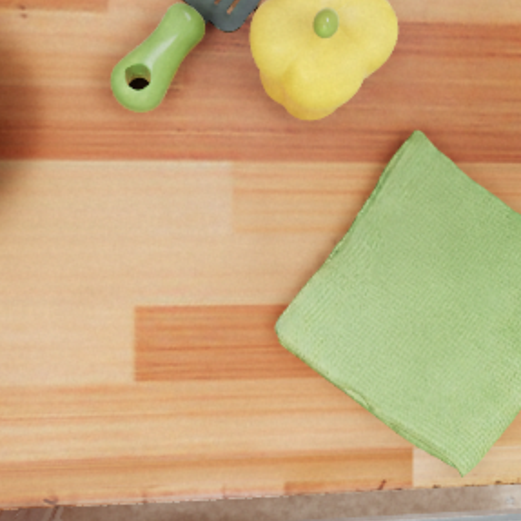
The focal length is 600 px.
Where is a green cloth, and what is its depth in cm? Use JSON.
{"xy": [431, 260], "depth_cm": 25.2}
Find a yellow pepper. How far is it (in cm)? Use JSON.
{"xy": [334, 46], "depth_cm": 19.7}
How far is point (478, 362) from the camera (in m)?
0.254
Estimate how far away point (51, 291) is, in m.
0.244
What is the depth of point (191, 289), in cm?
24.9
